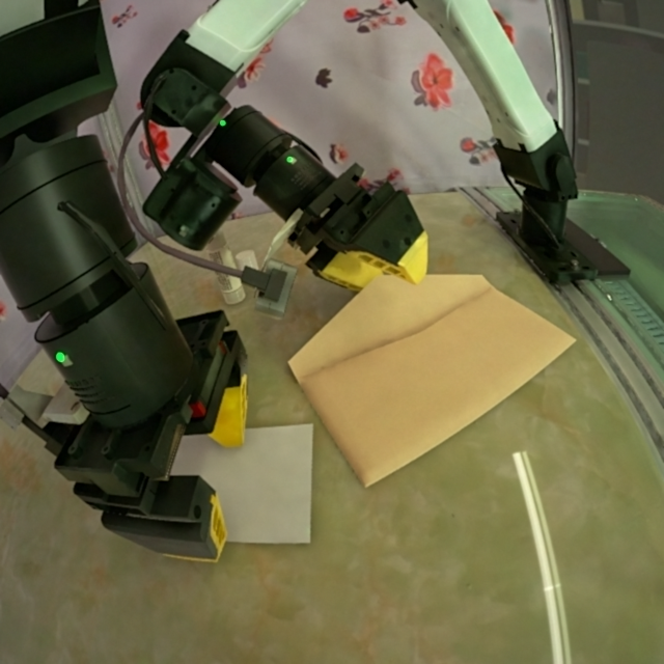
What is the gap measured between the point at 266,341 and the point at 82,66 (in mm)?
267

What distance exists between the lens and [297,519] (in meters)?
0.17

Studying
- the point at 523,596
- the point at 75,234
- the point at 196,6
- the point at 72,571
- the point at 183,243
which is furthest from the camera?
the point at 196,6

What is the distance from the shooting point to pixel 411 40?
0.47 m

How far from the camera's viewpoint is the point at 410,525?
0.528 feet

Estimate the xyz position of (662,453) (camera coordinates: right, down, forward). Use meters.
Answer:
(0.239, 0.088, 0.148)

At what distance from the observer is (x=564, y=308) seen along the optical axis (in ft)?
0.92

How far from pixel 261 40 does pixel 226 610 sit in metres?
0.38

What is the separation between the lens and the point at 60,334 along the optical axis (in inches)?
3.48

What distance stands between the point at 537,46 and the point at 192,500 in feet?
2.87

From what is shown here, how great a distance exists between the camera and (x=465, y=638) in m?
0.10

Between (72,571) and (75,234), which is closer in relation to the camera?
(75,234)

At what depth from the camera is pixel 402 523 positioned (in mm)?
163

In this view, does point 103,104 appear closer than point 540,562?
Yes

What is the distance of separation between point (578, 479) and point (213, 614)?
0.23 m

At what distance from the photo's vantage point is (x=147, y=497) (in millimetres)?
110

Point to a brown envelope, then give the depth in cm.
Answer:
(405, 397), 22.7 cm

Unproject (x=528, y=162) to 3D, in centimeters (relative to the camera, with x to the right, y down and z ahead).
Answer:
(21.1, -18.2, 28.7)
